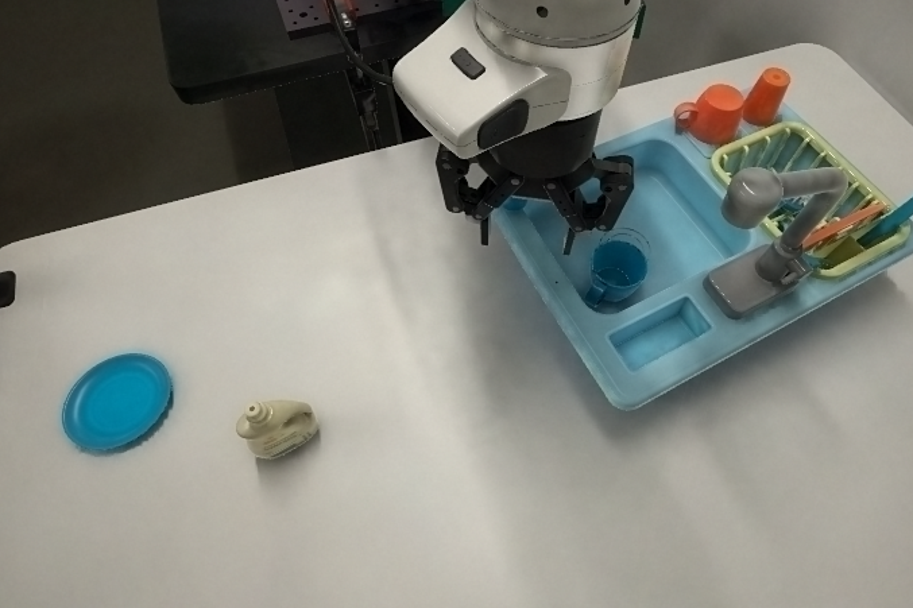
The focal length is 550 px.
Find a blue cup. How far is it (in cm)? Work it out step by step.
Location: (608, 259)
Opposite edges: (613, 301), (622, 241)
Size in pixels = sqrt((622 - 613)**2 + (301 - 241)**2) = 61 px
True size ~ 6.4 cm
Depth = focal length * true size / size in pixels = 550 * 6.4 / 61 = 57.7 cm
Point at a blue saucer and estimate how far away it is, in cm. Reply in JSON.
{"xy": [107, 415], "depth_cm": 53.7}
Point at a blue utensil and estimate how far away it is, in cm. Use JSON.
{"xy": [889, 224], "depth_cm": 56.5}
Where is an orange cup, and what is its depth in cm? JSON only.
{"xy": [770, 89], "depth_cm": 59.6}
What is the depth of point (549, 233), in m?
0.623
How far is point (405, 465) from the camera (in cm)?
52.7
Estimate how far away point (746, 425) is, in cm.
56.0
